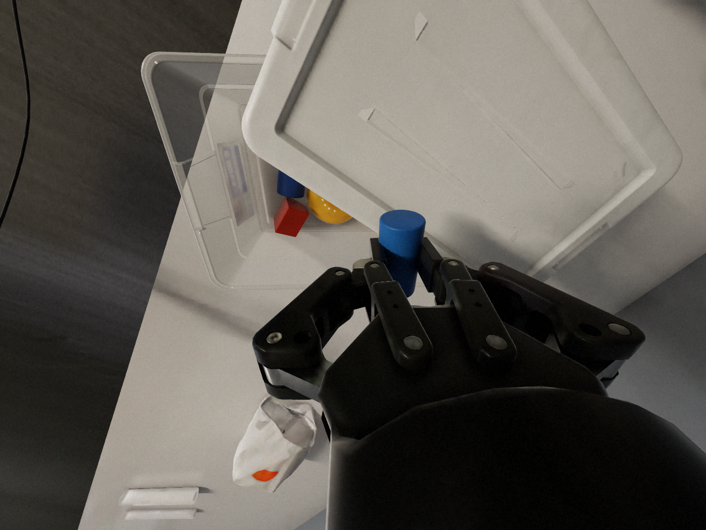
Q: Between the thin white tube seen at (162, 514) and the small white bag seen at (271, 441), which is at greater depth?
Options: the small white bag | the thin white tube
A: the thin white tube
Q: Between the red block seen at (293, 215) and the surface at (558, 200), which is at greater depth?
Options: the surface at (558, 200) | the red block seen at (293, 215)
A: the red block seen at (293, 215)
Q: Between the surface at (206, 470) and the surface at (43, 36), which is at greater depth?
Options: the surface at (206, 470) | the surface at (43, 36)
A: the surface at (43, 36)
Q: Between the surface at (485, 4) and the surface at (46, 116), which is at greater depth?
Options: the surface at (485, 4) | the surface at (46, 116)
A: the surface at (46, 116)
